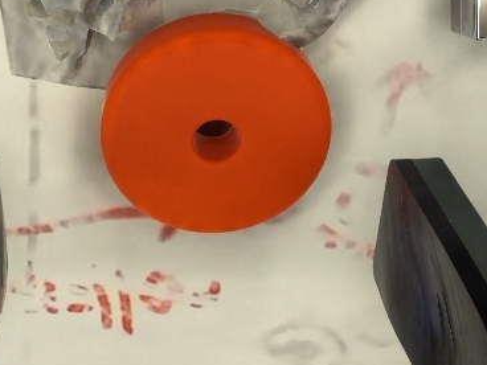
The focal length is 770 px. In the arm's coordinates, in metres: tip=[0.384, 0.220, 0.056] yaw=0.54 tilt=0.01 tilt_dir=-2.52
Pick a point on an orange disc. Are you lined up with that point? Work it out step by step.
Orange disc: at (195, 171)
Spot straight below the gripper: (190, 172)
Error right in the picture ≈ 0.001 m
Error up in the picture ≈ -0.001 m
Picture right, in the arm's axes = (cos(yaw), sin(yaw)) = (cos(0.54), sin(0.54)) = (0.858, 0.514)
Picture up, in the arm's axes = (-sin(yaw), cos(yaw)) = (-0.514, 0.858)
Move = error right × picture right + error up × picture up = 0.001 × (0.858, 0.514) + (-0.001) × (-0.514, 0.858) = (0.001, 0.000) m
Goal = tip + move = (0.384, 0.220) + (0.001, 0.000) = (0.385, 0.220) m
Distance to move = √(0.001² + 0.000²) = 0.001 m
Lined up (within 0.02 m)? 0.001 < 0.02, so yes
